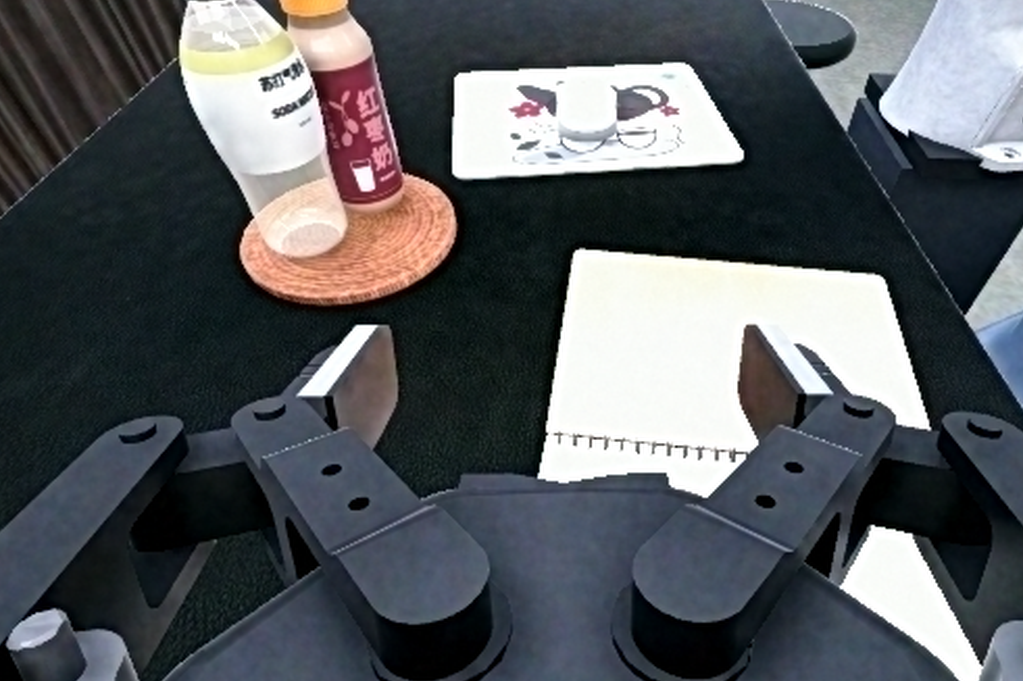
object width the clear bottle @ (288, 173) (m): 0.067
the clear bottle @ (288, 173) measured length (m): 0.159
estimated width of the white mouse @ (584, 117) (m): 0.055
larger camera distance the white mouse @ (584, 117) or the clear bottle @ (288, 173): white mouse
